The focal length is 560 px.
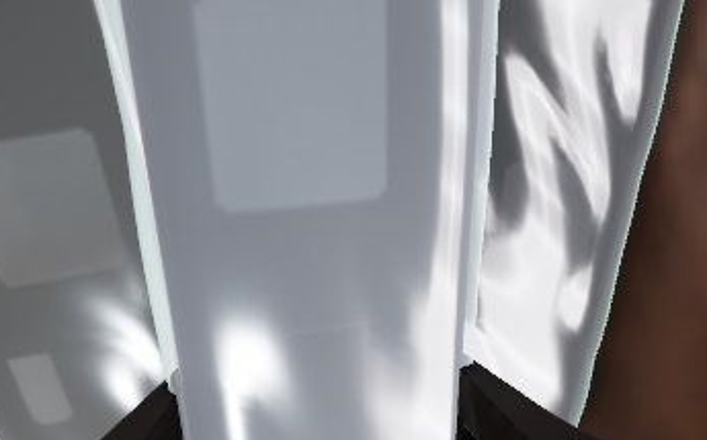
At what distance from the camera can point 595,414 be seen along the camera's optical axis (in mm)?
171

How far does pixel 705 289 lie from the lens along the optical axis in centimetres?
13.1

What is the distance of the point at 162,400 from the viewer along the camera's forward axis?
0.092 metres

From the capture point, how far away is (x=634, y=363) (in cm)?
15.5

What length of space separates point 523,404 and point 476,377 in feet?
0.039

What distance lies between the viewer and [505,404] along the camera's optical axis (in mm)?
87

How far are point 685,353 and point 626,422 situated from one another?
0.032 meters

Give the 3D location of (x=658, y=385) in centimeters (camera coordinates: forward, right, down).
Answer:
(14.7, 7.5, 4.1)

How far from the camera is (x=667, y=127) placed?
13.9 centimetres

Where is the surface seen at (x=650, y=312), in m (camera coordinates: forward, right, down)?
(0.148, 0.074, 0.023)

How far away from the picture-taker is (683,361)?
13.9 cm

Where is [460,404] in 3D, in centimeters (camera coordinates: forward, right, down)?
(10.4, 1.9, 3.3)

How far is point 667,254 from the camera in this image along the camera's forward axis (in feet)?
0.464

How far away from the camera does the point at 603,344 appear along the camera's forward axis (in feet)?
0.546
